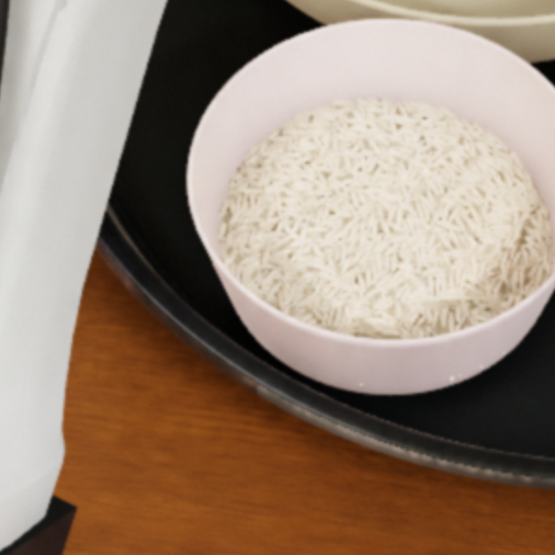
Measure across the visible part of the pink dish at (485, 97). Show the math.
Real size ≈ 11.9 cm
Opposite edges: (314, 29), (484, 369)
Size in the image = √((484 − 314)² + (369 − 29)²) = 380 px
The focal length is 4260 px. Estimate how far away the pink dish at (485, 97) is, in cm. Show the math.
Depth = focal length × real size / size in the image = 4260 × 11.9 / 380 = 133.4 cm
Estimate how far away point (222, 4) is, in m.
1.343
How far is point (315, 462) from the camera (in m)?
1.253
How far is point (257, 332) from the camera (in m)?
1.251
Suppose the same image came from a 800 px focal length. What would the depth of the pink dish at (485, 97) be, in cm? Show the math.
Depth = focal length × real size / size in the image = 800 × 11.9 / 380 = 25.1 cm
